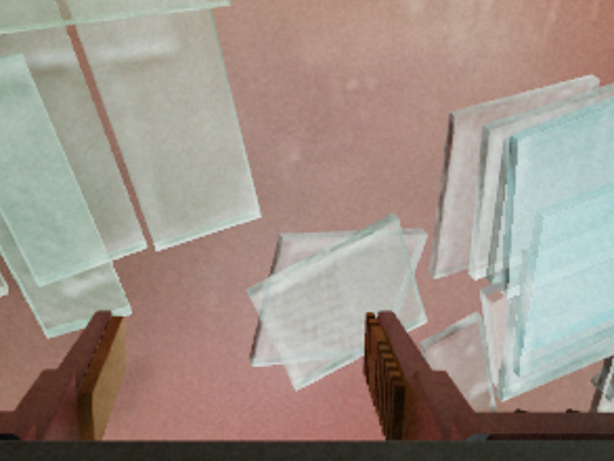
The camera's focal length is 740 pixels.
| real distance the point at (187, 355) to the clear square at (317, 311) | 43 mm. |
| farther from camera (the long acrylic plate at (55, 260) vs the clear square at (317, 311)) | The clear square. |
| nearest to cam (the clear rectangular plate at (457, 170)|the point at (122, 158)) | The point at (122, 158). |
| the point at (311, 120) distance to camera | 201 mm. |
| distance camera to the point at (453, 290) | 262 mm. |
